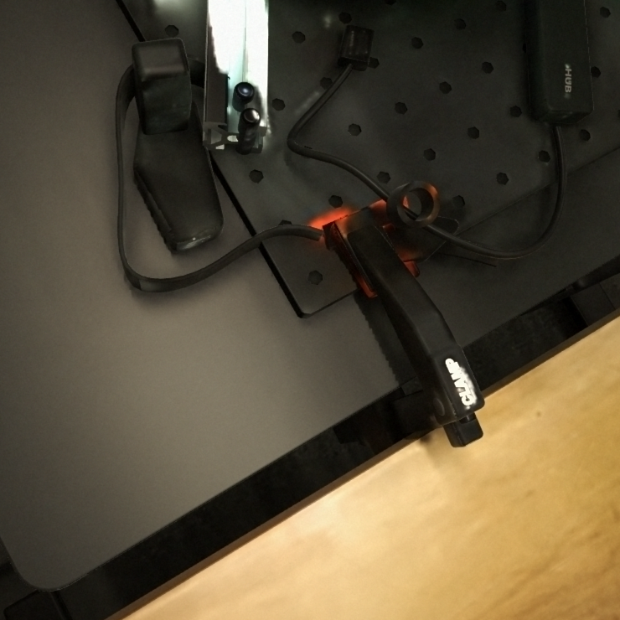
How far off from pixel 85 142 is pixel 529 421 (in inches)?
9.15

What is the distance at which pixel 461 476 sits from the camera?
30.0 centimetres

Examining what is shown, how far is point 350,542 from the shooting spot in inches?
11.26

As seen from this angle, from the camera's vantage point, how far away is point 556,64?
31.9cm

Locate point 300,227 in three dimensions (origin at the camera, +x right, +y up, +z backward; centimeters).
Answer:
(-0.4, 3.4, -28.2)

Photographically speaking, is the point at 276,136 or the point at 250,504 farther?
the point at 250,504

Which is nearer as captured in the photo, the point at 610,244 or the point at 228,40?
the point at 228,40

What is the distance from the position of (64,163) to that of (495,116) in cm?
19.6

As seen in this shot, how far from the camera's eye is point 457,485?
299 mm

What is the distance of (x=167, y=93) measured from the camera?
0.257 meters

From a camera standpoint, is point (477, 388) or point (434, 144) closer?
point (477, 388)

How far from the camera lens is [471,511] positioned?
298 millimetres

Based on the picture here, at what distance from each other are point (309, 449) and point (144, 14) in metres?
0.798

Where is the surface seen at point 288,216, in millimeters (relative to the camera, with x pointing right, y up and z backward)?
(-9, 40, -293)

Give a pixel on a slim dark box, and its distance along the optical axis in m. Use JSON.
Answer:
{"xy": [560, 11], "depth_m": 0.326}

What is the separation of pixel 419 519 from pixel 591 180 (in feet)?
0.600

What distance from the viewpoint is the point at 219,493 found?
0.273 metres

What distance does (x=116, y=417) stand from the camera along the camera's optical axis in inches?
10.72
